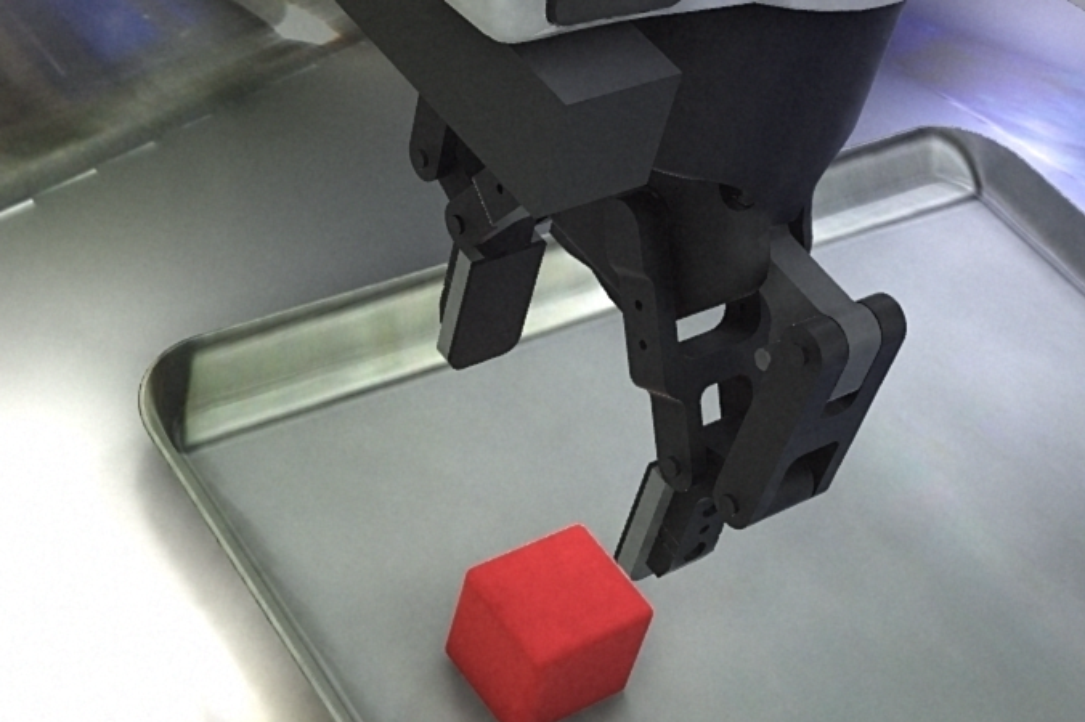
Query: For a two-finger grasp, how wide is the red block?
(A) 5.4 cm
(B) 3.0 cm
Result: A
